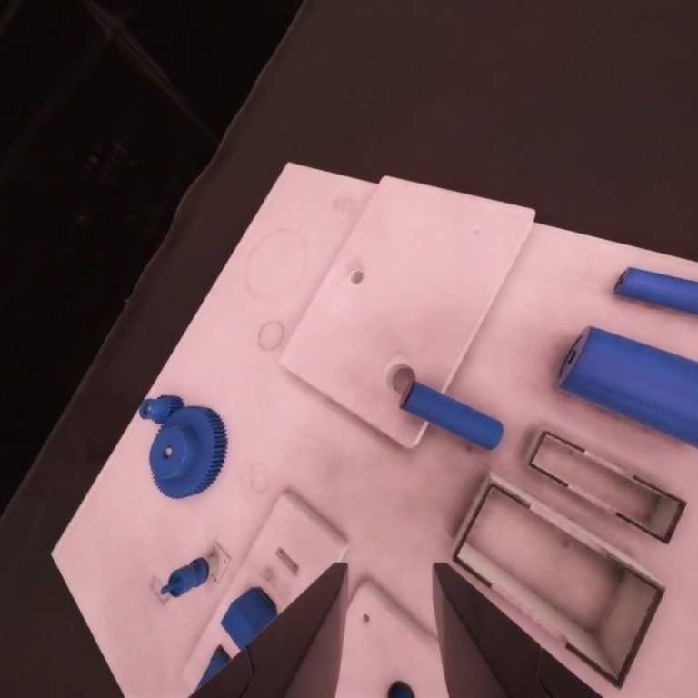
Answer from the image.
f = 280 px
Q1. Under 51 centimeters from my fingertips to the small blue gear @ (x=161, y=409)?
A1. Yes

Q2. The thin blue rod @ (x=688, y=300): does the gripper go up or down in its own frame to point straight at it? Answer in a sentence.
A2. In the tool frame, the vertical direction toward the thin blue rod @ (x=688, y=300) is up.

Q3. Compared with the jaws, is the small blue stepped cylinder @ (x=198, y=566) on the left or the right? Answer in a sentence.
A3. To center on the small blue stepped cylinder @ (x=198, y=566), the arm must translate left.

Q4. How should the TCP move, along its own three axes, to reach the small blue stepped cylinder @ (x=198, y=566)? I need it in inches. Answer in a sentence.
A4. The TCP reaches the small blue stepped cylinder @ (x=198, y=566) after a tool-frame translation of 4 inches left, 2 inches down and 4 inches forward.

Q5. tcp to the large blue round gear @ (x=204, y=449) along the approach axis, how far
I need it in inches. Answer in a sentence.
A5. The forward offset of the large blue round gear @ (x=204, y=449) from the gripper's fingertips along the gripper's axis is 5 inches.

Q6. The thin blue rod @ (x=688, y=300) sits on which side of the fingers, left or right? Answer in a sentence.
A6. Compared with the jaws, the thin blue rod @ (x=688, y=300) is off to the right.

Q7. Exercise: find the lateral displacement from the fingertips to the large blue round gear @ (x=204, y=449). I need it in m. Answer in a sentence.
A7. The left-right offset of the large blue round gear @ (x=204, y=449) with respect to the end effector is 0.13 meters left.

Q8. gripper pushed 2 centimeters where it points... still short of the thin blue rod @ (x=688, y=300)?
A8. Yes

